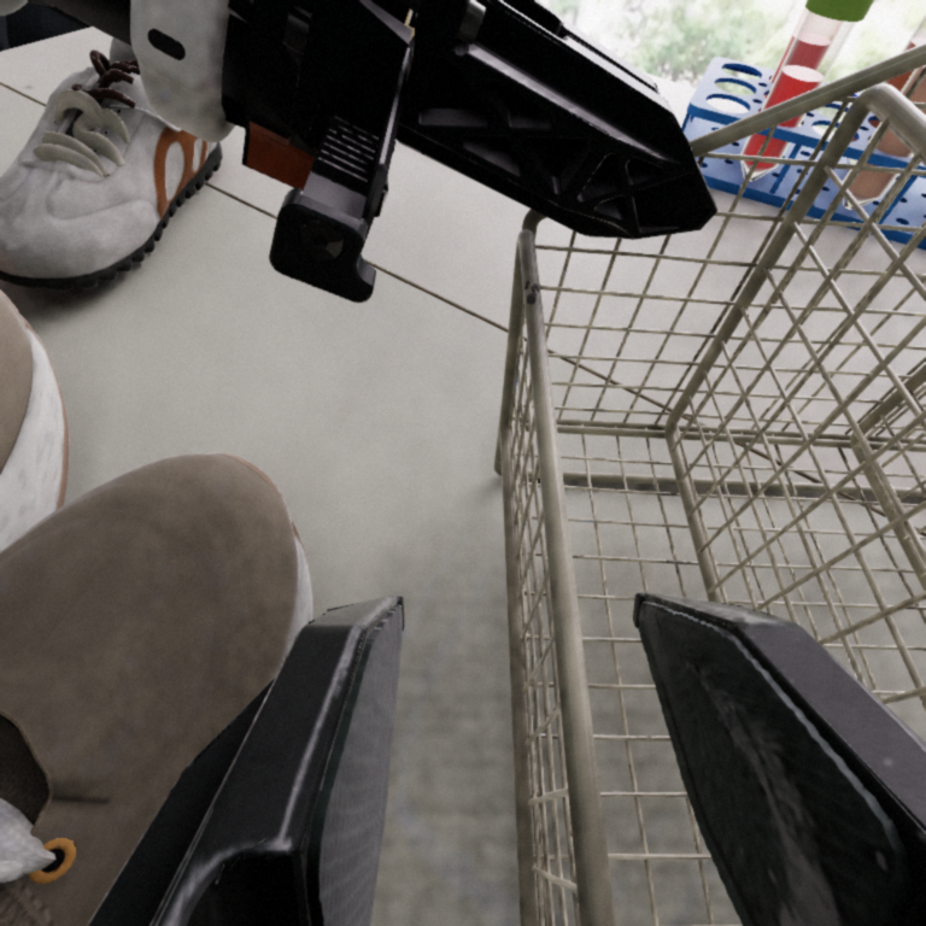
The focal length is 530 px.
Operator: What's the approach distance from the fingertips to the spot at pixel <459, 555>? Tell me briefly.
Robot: 110 millimeters forward.
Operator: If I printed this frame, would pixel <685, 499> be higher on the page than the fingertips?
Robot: Yep.
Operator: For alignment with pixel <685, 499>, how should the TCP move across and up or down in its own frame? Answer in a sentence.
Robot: Go 64 millimeters right and 12 millimeters down.
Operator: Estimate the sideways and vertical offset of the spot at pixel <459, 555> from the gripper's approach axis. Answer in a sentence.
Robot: Move 10 millimeters left and 44 millimeters down.
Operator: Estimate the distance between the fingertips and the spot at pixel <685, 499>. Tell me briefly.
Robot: About 108 millimeters.
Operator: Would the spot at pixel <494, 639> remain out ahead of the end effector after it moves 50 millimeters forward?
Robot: Yep
